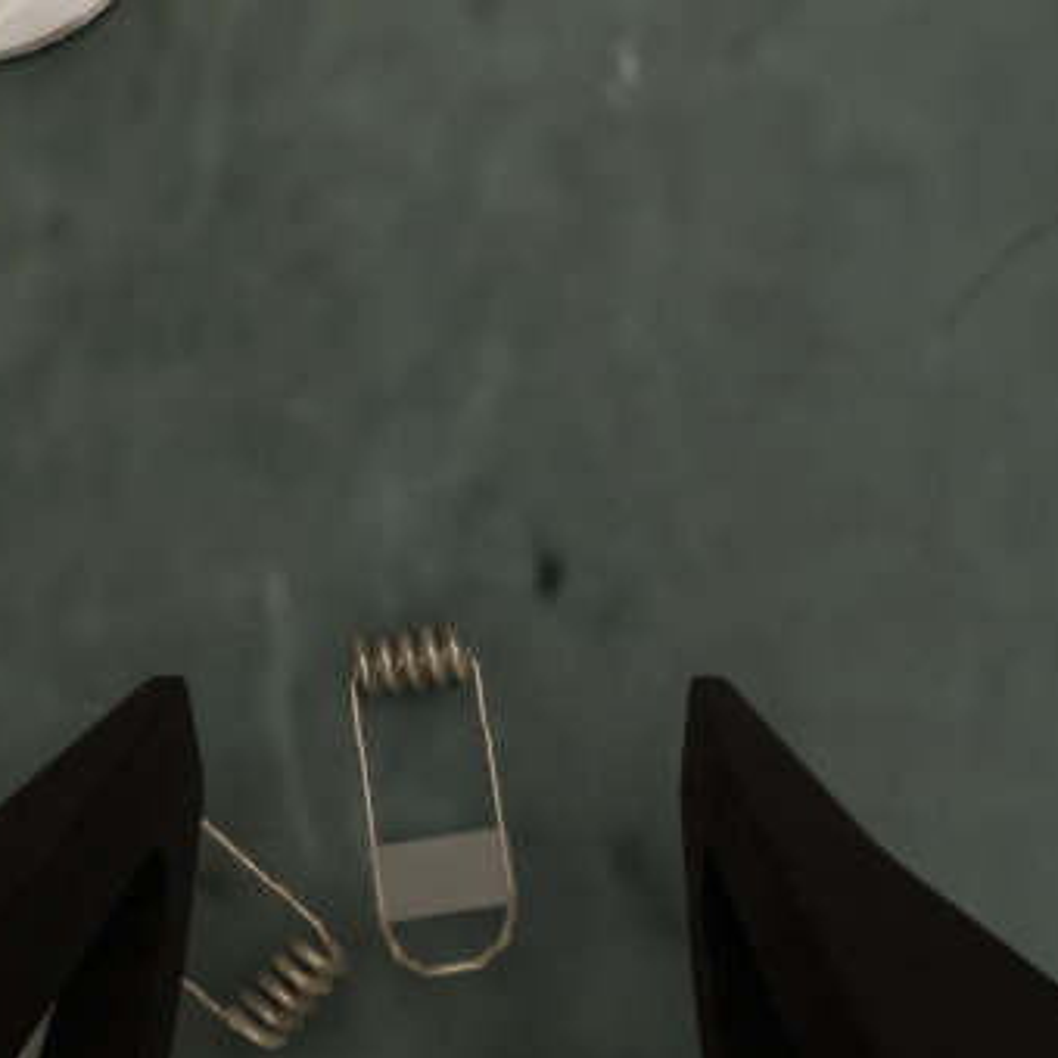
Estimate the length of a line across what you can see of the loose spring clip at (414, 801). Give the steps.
Actual size ≈ 1.6 cm
Endpoints: (364, 809), (500, 789)
Size in the image = √((500 − 364)² + (809 − 789)²) = 137 px
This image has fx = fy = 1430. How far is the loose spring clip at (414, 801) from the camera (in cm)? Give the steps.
Distance from the camera = focal length × actual size ÷ size in the image = 1430 × 1.6 ÷ 137 = 16.7 cm
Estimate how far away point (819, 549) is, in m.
0.173
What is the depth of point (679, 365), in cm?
17.5
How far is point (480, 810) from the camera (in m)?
0.169
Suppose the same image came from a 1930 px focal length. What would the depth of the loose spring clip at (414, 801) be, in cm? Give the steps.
Distance from the camera = focal length × actual size ÷ size in the image = 1930 × 1.6 ÷ 137 = 22.5 cm
